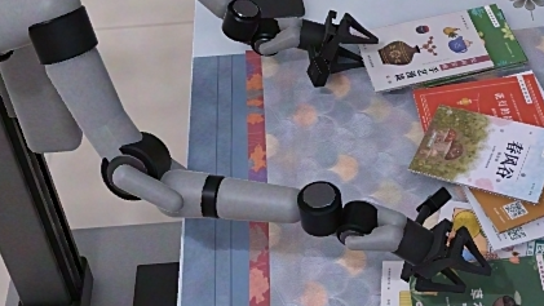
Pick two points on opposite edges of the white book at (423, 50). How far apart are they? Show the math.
Real size ≈ 22.9 cm
Endpoints: (364, 63), (480, 38)
Apparent size = √((480 − 364)² + (63 − 38)²) = 119 px
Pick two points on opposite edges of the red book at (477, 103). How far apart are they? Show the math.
Real size ≈ 23.2 cm
Endpoints: (416, 105), (543, 101)
Apparent size = √((543 − 416)² + (105 − 101)²) = 127 px
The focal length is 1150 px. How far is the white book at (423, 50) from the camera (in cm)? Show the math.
Depth = focal length × real size ÷ apparent size = 1150 × 22.9 ÷ 119 = 221.3 cm
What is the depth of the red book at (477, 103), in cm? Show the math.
Depth = focal length × real size ÷ apparent size = 1150 × 23.2 ÷ 127 = 210.1 cm
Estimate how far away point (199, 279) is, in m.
1.851
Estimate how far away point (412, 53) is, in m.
2.177
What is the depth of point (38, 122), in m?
1.937
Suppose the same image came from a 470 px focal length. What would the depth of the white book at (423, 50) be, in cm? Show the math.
Depth = focal length × real size ÷ apparent size = 470 × 22.9 ÷ 119 = 90.4 cm
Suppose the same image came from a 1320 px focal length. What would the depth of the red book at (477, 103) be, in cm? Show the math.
Depth = focal length × real size ÷ apparent size = 1320 × 23.2 ÷ 127 = 241.1 cm
